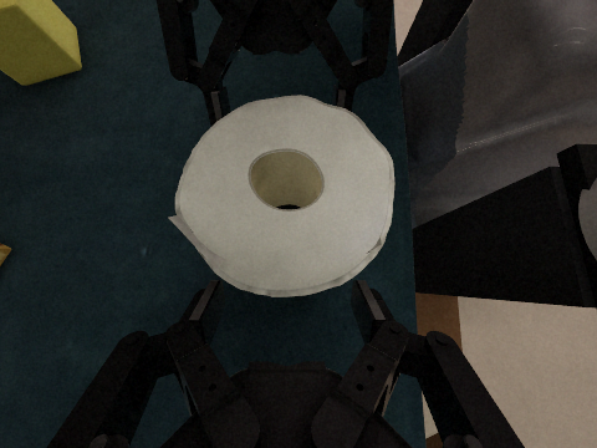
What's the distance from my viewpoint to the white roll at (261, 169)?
6.0 in.
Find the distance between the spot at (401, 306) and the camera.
8.4 in.
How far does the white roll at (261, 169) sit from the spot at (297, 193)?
2.2 in.
